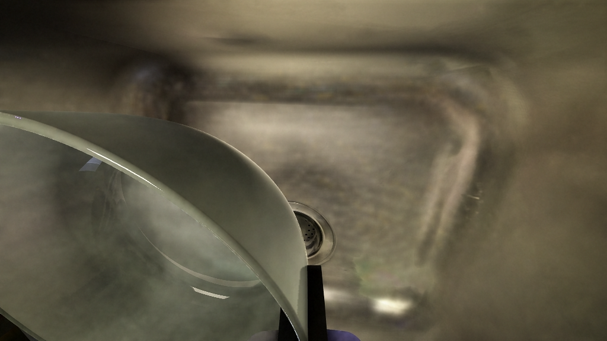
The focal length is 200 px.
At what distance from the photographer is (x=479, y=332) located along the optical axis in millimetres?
181

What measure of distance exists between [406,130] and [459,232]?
0.123 m

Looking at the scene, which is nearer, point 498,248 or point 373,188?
point 498,248

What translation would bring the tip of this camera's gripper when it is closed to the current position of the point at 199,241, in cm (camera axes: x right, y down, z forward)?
(-7.7, -0.1, 4.9)

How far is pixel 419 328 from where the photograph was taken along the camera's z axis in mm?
247

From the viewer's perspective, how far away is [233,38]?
0.407ft

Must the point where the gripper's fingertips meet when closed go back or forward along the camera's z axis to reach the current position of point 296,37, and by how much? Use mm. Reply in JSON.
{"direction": "forward", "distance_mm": 22}

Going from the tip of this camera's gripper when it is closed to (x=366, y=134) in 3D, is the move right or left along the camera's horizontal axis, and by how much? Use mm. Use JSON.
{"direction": "right", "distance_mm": 67}

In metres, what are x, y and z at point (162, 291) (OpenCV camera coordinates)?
(-0.115, 0.099, 0.161)

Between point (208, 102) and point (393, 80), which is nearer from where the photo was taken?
point (393, 80)

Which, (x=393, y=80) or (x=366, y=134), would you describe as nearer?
(x=393, y=80)

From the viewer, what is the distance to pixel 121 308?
0.145 m

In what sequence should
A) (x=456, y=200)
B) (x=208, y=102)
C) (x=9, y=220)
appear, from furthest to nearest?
(x=208, y=102) → (x=456, y=200) → (x=9, y=220)

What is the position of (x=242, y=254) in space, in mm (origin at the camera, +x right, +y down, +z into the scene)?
(-16, 22, 51)

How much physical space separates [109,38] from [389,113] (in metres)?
0.228

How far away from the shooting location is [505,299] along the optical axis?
15.8 cm

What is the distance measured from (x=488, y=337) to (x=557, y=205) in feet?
0.430

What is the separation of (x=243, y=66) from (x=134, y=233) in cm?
17.1

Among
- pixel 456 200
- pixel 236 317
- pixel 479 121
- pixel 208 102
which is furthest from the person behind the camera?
pixel 208 102

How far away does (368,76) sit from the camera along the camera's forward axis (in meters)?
0.178

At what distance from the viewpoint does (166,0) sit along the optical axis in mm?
77

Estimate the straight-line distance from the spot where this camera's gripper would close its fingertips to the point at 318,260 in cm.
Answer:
21.1

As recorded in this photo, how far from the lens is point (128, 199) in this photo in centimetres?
14.2

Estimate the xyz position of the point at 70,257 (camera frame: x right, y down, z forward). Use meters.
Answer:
(-0.156, 0.058, 0.131)

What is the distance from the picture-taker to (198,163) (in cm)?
6.3

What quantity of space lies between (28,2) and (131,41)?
0.062 meters

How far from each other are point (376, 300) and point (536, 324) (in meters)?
0.179
